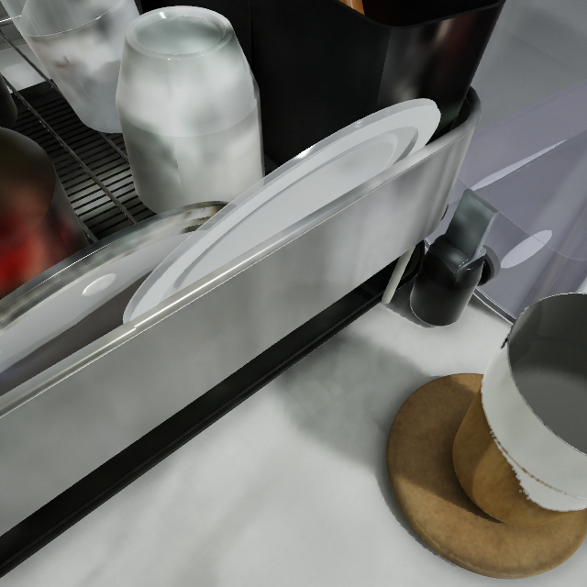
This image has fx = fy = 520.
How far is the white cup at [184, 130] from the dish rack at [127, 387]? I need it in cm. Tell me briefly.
~11.7 cm
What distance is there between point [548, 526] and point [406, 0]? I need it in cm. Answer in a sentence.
They're about 25.0 cm apart.
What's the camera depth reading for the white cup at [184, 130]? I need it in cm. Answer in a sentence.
I'd say 22.8 cm.
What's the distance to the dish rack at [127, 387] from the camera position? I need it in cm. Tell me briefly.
Approximately 17.1 cm.
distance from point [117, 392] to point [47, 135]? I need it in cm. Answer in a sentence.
My estimate is 31.3 cm.
